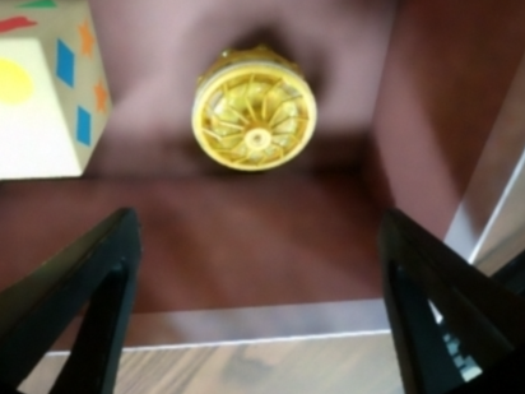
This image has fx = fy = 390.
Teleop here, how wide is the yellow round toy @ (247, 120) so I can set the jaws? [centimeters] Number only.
4.9
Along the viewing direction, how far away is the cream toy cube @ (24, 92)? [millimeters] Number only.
117
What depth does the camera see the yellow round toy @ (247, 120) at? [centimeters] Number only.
15.0
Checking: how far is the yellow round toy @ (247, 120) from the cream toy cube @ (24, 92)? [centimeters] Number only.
7.4
